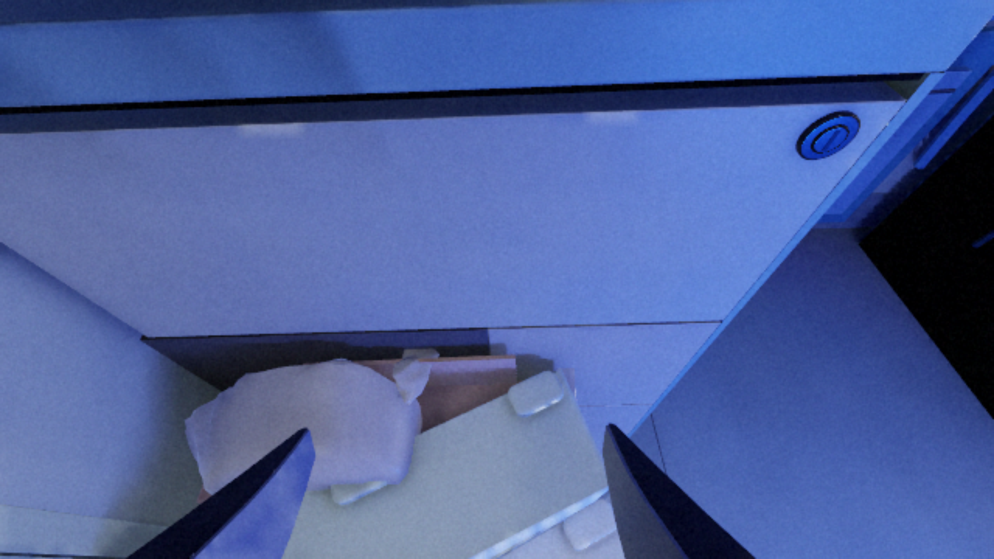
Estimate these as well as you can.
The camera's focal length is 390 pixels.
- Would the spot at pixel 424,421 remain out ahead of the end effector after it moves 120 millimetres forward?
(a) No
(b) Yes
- (b)
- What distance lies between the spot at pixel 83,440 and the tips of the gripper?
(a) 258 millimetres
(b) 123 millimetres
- (a)
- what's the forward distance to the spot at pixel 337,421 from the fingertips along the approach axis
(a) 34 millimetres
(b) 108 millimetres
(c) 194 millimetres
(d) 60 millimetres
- (b)
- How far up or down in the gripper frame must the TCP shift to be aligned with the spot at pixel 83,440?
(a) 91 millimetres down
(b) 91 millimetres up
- (a)
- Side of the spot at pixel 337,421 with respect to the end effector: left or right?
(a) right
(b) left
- (b)
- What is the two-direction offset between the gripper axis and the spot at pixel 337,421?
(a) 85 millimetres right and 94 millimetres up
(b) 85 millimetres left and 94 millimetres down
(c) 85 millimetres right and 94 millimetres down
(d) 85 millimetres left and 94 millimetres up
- (b)
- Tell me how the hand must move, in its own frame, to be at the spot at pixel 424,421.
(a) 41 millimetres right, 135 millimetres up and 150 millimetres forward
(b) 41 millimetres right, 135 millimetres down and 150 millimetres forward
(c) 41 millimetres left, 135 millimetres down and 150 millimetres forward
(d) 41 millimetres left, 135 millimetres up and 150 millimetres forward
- (c)
